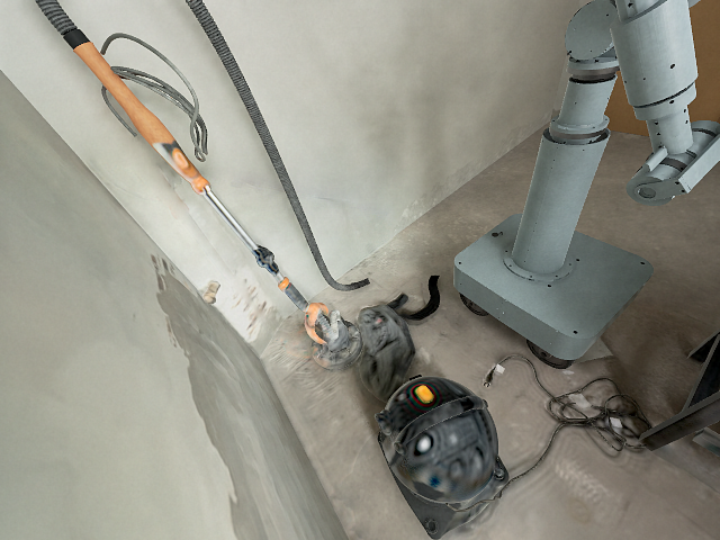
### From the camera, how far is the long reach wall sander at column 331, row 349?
136.2 cm

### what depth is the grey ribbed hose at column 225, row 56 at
83.1 cm

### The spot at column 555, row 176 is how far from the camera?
87.1 cm

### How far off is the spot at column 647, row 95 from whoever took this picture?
42.9 cm

